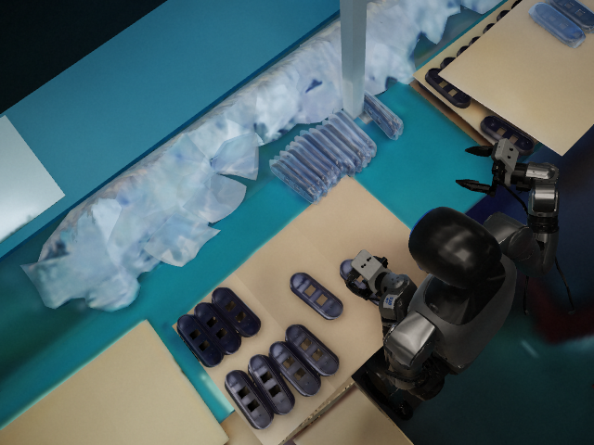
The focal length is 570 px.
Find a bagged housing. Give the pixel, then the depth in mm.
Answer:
(338,152), 1506 mm

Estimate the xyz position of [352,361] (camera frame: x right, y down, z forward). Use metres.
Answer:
(0.131, 0.329, 1.355)

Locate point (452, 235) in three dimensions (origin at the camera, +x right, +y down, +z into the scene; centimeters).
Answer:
(24.1, 1.9, 88.6)

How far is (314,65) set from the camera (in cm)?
164.0

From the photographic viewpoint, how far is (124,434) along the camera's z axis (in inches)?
53.01

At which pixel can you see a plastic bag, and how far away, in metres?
(169, 239), 1.490 metres

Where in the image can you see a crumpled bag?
[206, 134]

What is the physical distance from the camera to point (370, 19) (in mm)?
1637

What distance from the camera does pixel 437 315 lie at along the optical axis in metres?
1.031

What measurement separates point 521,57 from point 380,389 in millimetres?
1067

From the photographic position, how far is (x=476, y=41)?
1.617 m

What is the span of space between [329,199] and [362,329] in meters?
0.355

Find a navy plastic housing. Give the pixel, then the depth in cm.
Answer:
(244, 325), 139.4 cm

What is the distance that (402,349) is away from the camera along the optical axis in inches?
41.01

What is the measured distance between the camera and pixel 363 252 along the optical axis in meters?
1.283

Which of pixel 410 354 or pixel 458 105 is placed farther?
pixel 458 105

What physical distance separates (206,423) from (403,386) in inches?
18.83

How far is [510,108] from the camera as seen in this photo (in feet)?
5.008

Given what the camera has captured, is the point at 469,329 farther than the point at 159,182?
No

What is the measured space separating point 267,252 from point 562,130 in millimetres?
831

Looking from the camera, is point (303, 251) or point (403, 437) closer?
point (403, 437)
